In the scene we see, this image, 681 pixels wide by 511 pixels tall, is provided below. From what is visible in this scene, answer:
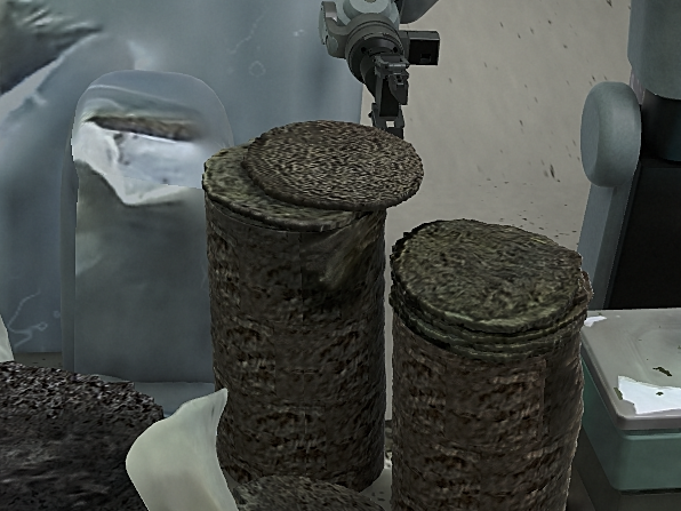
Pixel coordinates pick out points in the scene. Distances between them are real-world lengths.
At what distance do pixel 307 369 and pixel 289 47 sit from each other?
1335 millimetres

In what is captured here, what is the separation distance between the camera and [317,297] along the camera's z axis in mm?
2270

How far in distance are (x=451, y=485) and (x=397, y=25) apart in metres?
0.725

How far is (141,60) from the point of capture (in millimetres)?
3525

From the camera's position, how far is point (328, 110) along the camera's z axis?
3.630m

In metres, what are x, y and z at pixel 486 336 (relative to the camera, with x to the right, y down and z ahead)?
(0.152, 0.085, 2.093)

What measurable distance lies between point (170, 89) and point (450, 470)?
1296 millimetres

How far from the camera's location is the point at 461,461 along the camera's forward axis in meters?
2.182

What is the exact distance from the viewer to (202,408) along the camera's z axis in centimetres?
218.6

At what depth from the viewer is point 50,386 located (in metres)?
2.386

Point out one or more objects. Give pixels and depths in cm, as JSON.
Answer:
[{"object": "thin speckled disc", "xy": [301, 161], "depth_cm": 233.0}]

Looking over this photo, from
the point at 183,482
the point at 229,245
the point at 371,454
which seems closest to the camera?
the point at 183,482

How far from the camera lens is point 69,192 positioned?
321.2 cm

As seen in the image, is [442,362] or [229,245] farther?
[229,245]

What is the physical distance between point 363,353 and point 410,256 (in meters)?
0.212

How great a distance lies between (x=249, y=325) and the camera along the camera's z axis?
7.565ft

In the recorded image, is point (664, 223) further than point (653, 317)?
Yes

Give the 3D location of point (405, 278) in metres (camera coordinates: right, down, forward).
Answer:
(0.069, 0.024, 2.143)
